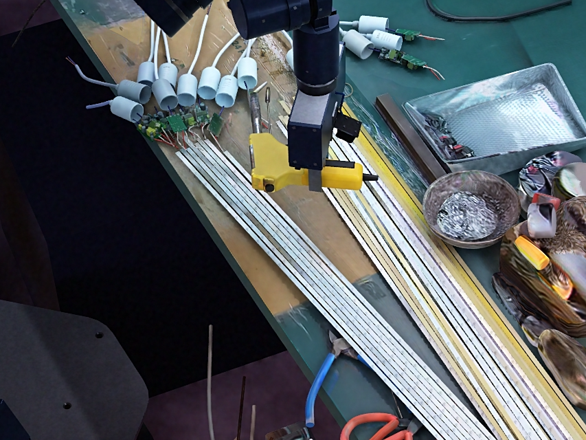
Looking through the camera, the point at (453, 27) is about 2.66 m away.
From the viewpoint of this photo, the white led strip at (541, 416) is 2.17 m away.
The distance from the camera to the red handled scissors at (411, 430) is 2.16 m.
